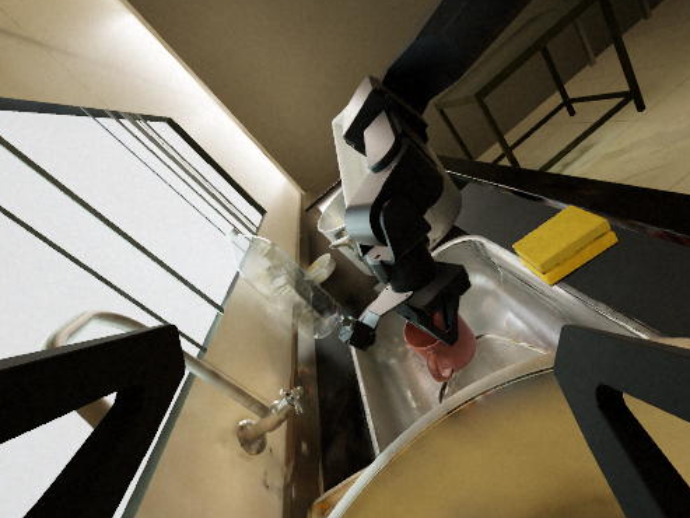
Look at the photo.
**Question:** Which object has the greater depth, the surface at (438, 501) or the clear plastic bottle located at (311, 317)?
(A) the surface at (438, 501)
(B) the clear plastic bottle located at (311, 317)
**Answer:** B

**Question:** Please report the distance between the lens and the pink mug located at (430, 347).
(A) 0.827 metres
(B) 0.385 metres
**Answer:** B

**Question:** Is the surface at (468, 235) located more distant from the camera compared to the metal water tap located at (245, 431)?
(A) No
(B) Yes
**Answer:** B

